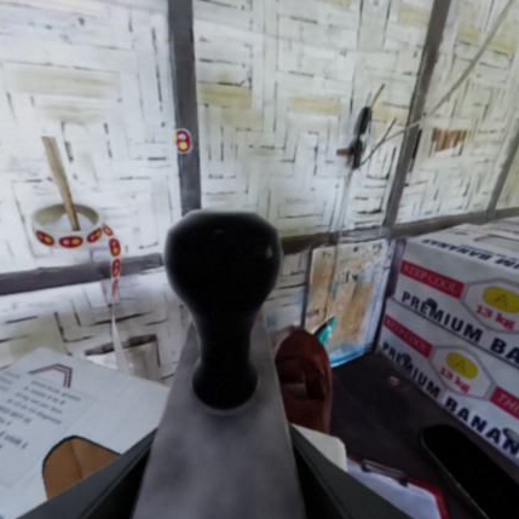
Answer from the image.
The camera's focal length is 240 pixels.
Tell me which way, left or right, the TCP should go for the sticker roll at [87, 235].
Left
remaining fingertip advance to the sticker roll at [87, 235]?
310 mm
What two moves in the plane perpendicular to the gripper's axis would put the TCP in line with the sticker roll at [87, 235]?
Left: 240 mm; down: 18 mm
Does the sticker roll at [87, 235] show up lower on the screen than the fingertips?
No
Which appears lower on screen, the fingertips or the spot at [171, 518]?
The spot at [171, 518]
